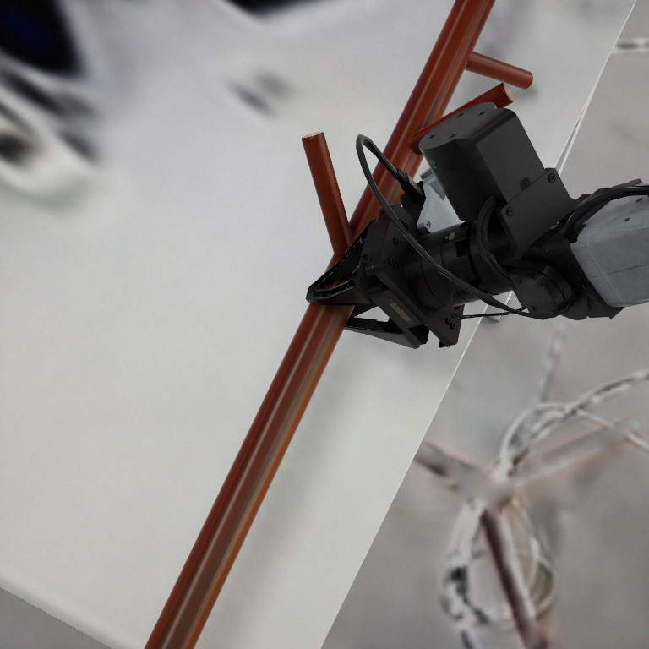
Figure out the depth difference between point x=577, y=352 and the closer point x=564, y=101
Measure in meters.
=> Compared with point x=564, y=101, point x=577, y=352 is farther from the lens by 0.70 m.
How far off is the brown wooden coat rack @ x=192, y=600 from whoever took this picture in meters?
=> The brown wooden coat rack @ x=192, y=600 appears at a camera distance of 0.72 m.
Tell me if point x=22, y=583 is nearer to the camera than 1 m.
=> yes
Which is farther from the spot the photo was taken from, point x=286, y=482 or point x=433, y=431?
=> For point x=286, y=482 versus point x=433, y=431, the deeper object is point x=433, y=431.
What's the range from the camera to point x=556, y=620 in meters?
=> Seen from the camera, point x=556, y=620 lies at a depth of 1.51 m.
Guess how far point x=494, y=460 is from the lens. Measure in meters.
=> The depth at point x=494, y=460 is 1.61 m.
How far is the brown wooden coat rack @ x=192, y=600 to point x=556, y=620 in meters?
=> The segment joining the brown wooden coat rack @ x=192, y=600 and point x=556, y=620 has a length of 0.94 m.
